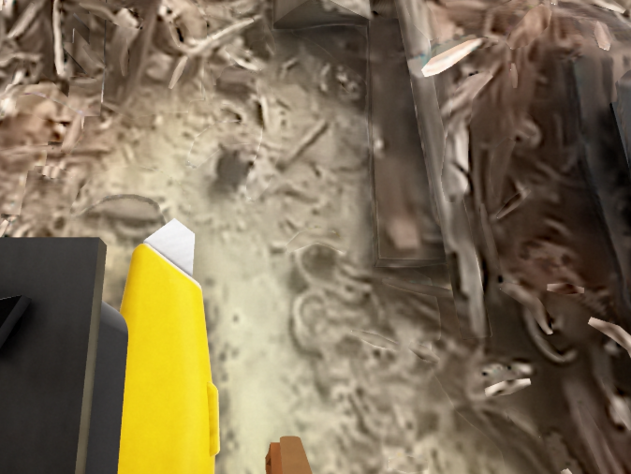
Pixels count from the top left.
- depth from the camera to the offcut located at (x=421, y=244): 0.155 meters.
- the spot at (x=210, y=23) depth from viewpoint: 0.177 meters.
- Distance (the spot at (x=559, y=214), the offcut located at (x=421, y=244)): 0.036 meters.
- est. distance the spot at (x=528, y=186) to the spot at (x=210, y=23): 0.114 meters.
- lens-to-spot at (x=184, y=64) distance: 0.163 meters.
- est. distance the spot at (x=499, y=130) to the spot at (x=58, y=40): 0.140 meters.
